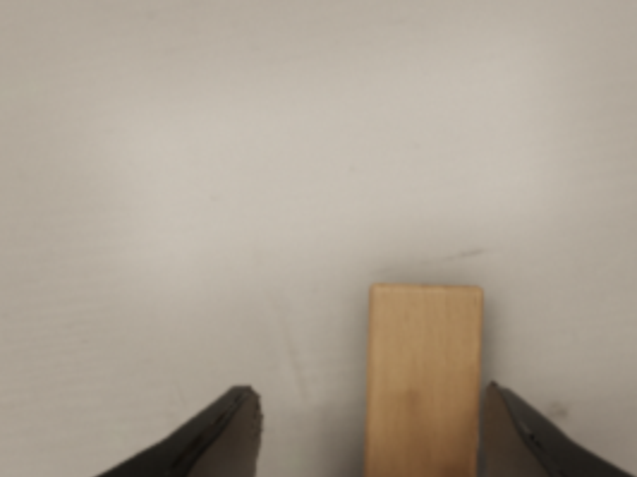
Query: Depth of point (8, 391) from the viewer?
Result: Looks like 8.1 inches.
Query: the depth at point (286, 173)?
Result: 8.0 inches.
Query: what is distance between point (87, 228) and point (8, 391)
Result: The distance is about 2.2 inches.
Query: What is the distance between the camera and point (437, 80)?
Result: About 7.8 inches.
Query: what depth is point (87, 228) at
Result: About 8.2 inches.
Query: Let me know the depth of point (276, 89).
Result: Approximately 8.1 inches.
